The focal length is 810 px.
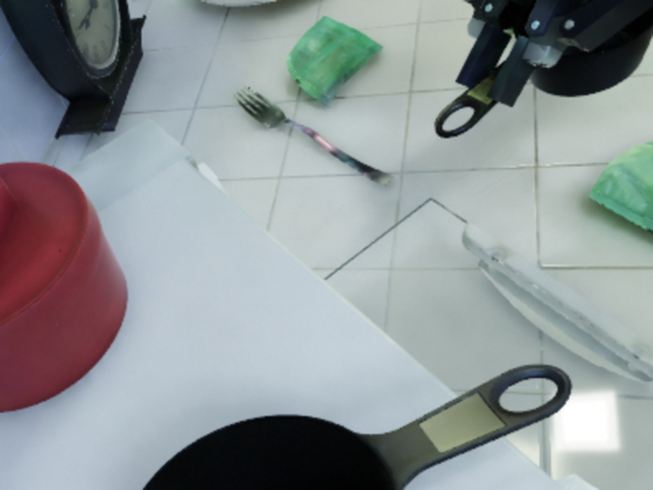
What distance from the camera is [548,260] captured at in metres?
0.652

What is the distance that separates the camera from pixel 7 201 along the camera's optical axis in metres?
0.387

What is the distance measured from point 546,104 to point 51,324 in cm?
54.7

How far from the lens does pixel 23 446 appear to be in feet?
1.200

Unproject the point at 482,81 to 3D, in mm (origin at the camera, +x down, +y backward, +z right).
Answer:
(-96, -508, 91)

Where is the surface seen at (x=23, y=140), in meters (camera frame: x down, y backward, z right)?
(-0.106, -0.798, -0.306)

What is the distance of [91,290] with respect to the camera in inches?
14.76

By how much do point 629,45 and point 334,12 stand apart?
47.7 cm

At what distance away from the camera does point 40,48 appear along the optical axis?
0.764 metres

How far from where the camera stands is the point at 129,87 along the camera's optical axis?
899mm

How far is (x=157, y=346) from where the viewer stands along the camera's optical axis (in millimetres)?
395

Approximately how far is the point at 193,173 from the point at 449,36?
464 mm

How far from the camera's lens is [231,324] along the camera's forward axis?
396 mm

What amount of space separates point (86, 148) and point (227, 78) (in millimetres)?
170
